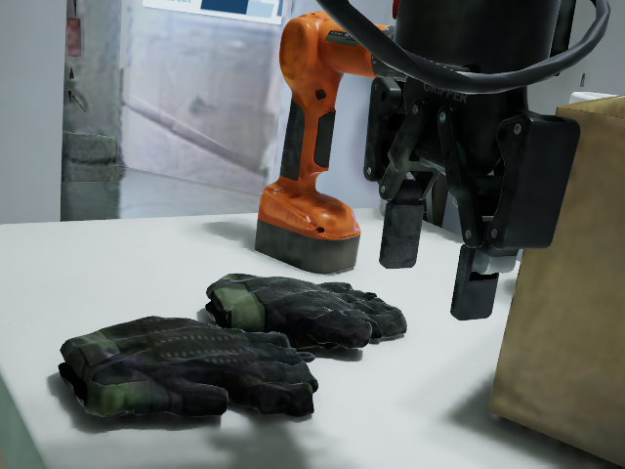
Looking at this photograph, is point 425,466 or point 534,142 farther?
point 425,466

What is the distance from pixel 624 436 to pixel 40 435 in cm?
35.1

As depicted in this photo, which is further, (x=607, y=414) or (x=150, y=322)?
(x=150, y=322)

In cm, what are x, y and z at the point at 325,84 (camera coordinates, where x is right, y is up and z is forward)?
(1.3, 15.0, 74.3)

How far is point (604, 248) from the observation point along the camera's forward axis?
0.443 meters

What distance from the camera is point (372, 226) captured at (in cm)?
96.9

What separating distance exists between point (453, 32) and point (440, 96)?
4.4cm

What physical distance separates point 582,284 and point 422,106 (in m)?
0.169

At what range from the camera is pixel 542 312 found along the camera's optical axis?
1.555 feet

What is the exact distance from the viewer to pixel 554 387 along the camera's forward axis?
18.84 inches

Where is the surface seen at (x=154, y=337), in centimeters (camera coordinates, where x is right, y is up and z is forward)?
(-10.7, -7.0, 50.3)

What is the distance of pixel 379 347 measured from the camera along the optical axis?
1.987ft

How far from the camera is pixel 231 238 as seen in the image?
2.754 ft

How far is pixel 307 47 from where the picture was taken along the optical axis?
722mm

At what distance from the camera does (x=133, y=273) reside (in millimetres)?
698

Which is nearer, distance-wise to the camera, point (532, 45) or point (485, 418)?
point (532, 45)

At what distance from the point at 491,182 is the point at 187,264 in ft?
1.467
